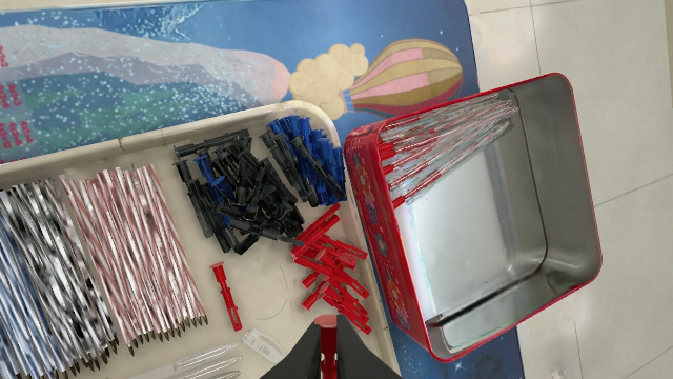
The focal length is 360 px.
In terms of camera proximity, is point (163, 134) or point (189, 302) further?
point (189, 302)

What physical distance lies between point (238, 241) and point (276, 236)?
0.104 ft

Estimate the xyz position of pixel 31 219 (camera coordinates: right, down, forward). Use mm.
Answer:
(-186, 18, 219)

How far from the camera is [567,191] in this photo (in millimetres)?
334

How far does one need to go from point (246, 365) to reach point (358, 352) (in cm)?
21.7

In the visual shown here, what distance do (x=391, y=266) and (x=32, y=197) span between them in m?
0.246

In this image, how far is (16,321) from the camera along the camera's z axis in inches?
8.76

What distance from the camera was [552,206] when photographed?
35.4 centimetres

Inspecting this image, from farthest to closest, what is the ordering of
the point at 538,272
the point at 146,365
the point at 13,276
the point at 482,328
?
the point at 538,272 → the point at 482,328 → the point at 146,365 → the point at 13,276

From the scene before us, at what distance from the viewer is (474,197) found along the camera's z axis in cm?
34.3

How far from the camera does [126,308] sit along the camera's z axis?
244mm

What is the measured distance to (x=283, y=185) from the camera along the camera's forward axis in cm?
25.8

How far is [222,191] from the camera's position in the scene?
249mm

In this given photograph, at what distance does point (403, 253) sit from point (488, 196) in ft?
0.469

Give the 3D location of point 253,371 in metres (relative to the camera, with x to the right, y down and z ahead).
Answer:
(-0.064, 0.141, 0.280)

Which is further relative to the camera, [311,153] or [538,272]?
[538,272]

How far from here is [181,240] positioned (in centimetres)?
25.7

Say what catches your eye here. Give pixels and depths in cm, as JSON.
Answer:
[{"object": "red striped ink refill", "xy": [75, 206], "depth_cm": 23.1}, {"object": "red tin box", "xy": [468, 239], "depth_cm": 34.3}, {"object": "clear pen barrel", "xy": [195, 362], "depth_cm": 25.6}, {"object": "assembled red pen", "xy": [466, 154], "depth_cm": 32.7}, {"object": "beige plastic tray", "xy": [264, 282], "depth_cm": 27.9}, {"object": "black push button", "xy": [184, 170], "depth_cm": 24.8}]
